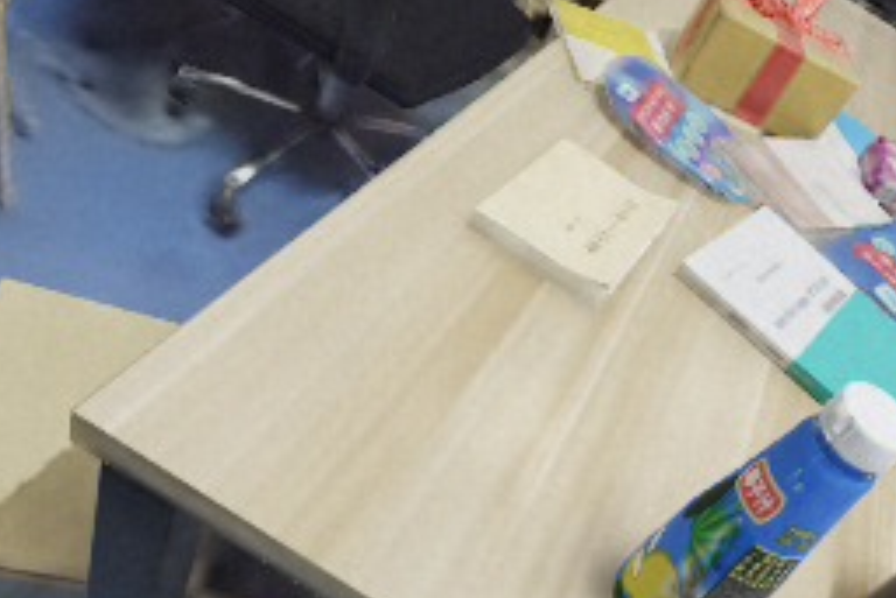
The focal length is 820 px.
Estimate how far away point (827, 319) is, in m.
0.836
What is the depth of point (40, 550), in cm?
68.2
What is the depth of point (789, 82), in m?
1.057
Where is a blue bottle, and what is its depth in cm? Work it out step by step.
Pixel: (796, 512)
Edge pixels: (696, 493), (780, 586)
Apparent span = √((780 - 696)² + (586 - 493)²) = 125 px
Physical span ≈ 6.6 cm
Depth = focal length × physical span / apparent span = 820 × 6.6 / 125 = 43.3 cm
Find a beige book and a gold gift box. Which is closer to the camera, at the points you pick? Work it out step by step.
Beige book: at (537, 218), depth ≈ 72.7 cm
Gold gift box: at (754, 82), depth ≈ 106.1 cm
Depths: 72.7 < 106.1
Answer: beige book
